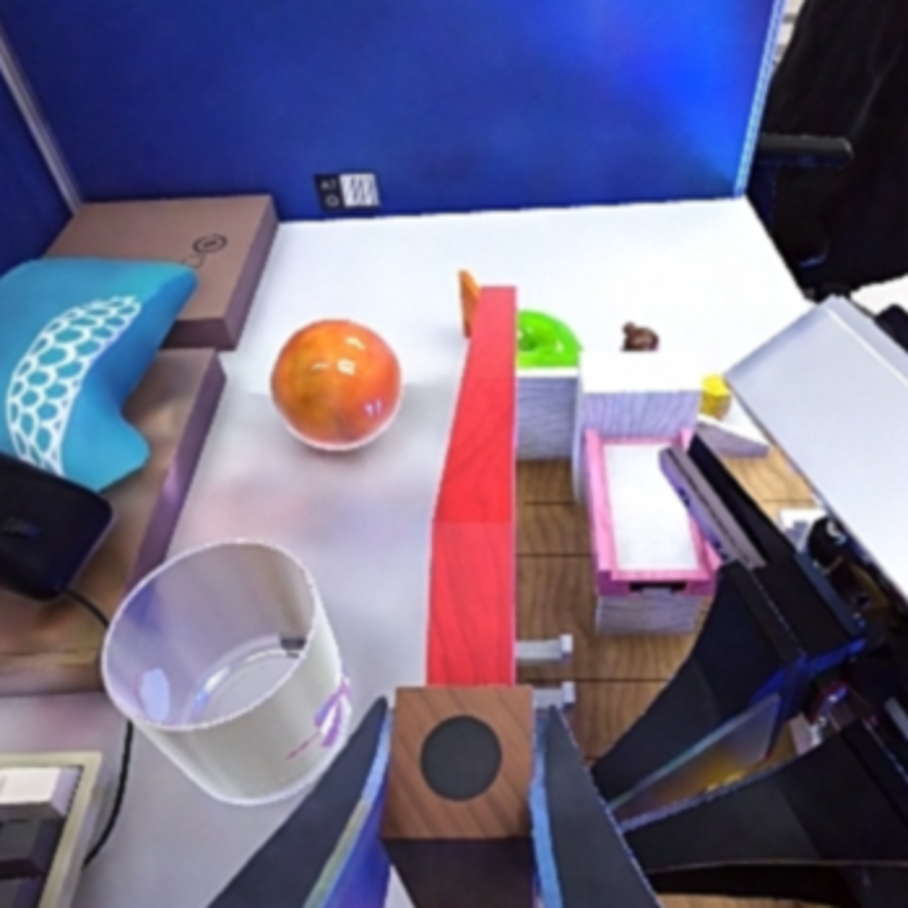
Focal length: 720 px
Looking at the fruit @ x=344, y=401 and the cup, the camera sits closer to the cup.
The fruit @ x=344, y=401 has a width of seven centimetres.
